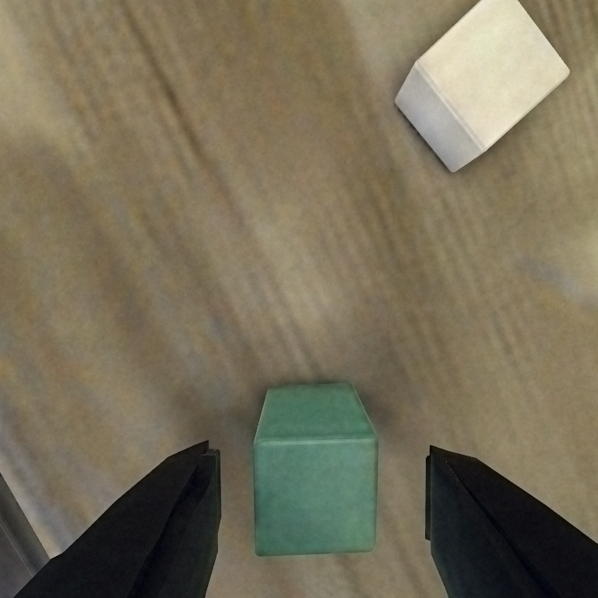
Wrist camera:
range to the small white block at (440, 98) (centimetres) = 7
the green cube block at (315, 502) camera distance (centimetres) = 6
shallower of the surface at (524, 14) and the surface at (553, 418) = surface at (524, 14)
